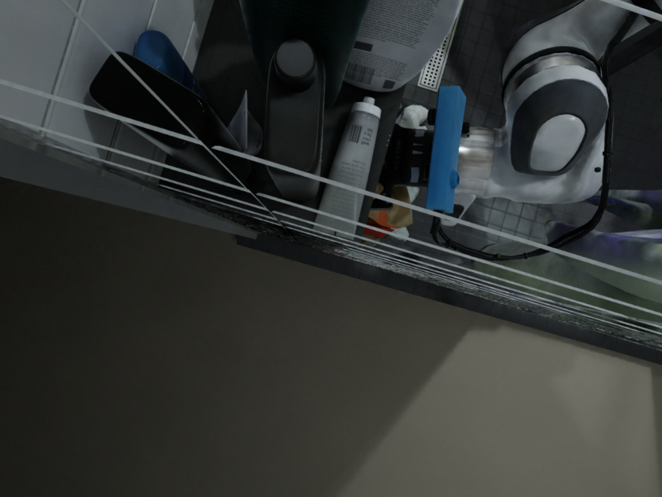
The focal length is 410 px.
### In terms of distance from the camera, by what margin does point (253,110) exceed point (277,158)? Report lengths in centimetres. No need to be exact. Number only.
14

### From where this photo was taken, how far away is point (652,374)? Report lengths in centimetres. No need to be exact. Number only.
146

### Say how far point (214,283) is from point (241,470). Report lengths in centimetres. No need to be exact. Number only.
63

